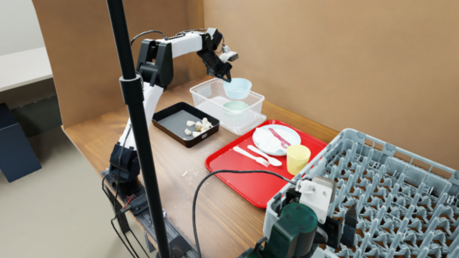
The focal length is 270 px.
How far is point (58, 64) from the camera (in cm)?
104.4
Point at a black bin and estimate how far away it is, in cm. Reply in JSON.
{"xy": [177, 115], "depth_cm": 122.3}
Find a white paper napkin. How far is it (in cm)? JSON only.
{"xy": [264, 141], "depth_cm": 100.7}
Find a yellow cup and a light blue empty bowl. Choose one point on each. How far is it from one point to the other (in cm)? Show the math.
Yellow cup: at (296, 157), depth ≈ 92.3 cm
Light blue empty bowl: at (237, 90), depth ≈ 116.4 cm
Difference in the image plane ≈ 32.5 cm
Depth difference = 116.4 − 92.3 = 24.1 cm
Total distance = √(difference in the image plane² + depth difference²) = √(32.5² + 24.1²) = 40.5 cm
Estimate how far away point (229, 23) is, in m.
1.342
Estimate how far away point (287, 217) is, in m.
0.412
